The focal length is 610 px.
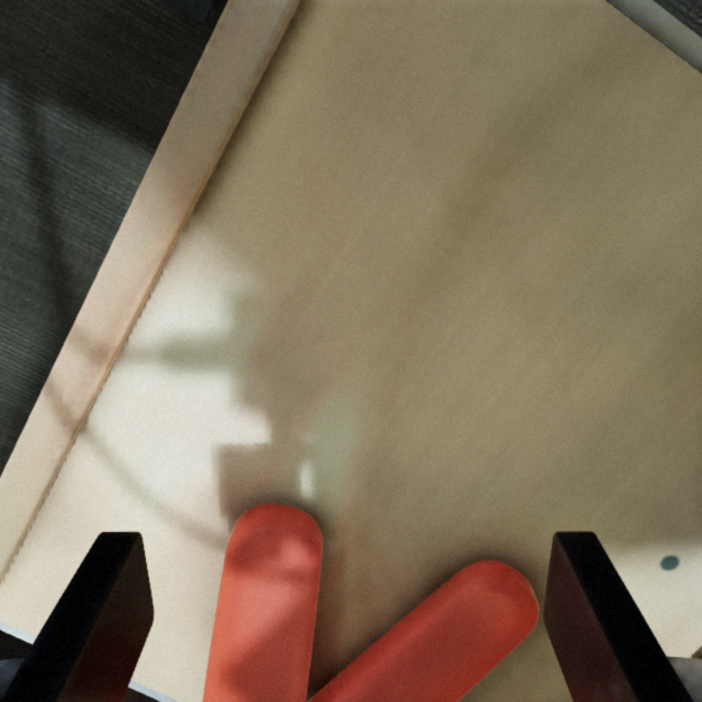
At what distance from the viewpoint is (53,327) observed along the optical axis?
95.5 centimetres

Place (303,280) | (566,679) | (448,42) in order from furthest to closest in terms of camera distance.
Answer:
(303,280), (448,42), (566,679)

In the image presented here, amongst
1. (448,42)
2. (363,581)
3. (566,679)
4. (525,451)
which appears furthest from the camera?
(363,581)

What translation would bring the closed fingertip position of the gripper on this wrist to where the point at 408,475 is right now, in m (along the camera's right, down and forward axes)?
(0.024, 0.011, 0.120)

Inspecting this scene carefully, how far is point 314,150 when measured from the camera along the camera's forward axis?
0.20m

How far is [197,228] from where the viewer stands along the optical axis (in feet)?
0.69

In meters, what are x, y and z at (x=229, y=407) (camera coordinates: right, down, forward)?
(-0.047, 0.022, 0.234)

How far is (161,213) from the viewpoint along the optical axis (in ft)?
0.67

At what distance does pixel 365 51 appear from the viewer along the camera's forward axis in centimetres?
19.0

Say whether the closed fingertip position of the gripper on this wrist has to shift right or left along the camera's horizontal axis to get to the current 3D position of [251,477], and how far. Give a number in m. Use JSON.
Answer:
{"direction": "left", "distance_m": 0.039}

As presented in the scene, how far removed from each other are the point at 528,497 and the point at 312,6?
0.19 meters

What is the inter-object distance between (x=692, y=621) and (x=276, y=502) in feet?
0.62

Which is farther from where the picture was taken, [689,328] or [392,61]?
[689,328]

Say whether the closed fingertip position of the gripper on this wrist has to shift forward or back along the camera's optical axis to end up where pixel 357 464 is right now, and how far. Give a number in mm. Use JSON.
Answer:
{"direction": "forward", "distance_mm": 119}

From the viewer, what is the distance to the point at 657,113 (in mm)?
194

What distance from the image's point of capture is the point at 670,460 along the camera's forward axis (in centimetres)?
23.8

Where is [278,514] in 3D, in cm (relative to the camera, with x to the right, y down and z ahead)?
(-2.9, 6.4, 23.9)

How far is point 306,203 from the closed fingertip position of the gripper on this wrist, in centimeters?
12.3

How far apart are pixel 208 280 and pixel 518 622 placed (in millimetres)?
183

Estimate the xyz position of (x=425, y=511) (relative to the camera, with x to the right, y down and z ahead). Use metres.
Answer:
(0.030, 0.066, 0.249)

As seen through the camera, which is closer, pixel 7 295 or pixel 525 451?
pixel 525 451

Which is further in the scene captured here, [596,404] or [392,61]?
[596,404]

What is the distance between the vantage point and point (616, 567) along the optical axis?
25.7cm

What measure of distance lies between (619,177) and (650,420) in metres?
0.09

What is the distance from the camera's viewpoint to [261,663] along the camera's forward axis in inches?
9.95

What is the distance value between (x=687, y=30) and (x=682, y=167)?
0.04m

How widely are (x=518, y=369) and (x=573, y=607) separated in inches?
5.24
